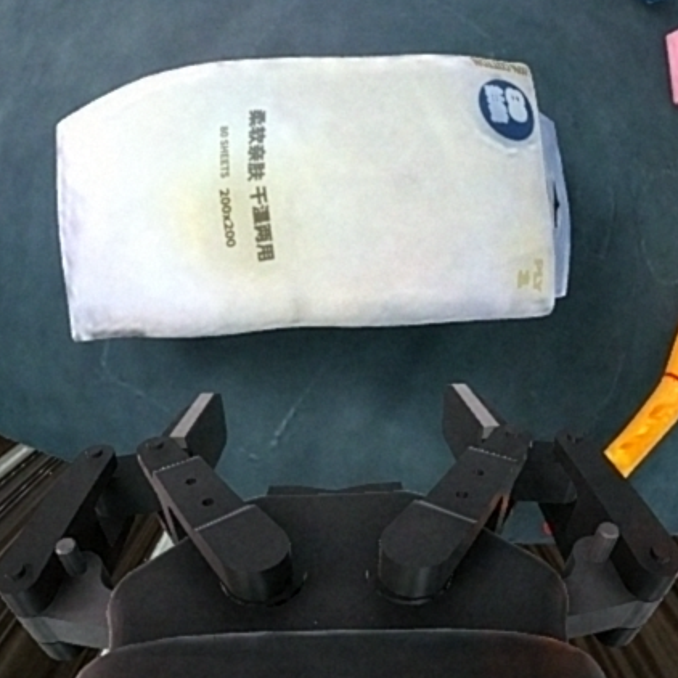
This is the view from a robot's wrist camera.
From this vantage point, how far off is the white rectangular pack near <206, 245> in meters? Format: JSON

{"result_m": 0.138}

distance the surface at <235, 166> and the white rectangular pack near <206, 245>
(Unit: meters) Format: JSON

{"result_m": 0.032}

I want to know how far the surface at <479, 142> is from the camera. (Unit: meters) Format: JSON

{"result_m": 0.127}

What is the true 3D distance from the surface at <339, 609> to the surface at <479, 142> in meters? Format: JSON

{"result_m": 0.150}

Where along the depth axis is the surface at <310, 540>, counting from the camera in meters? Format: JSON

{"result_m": 0.066}

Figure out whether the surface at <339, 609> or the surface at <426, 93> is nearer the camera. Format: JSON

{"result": "surface at <339, 609>"}

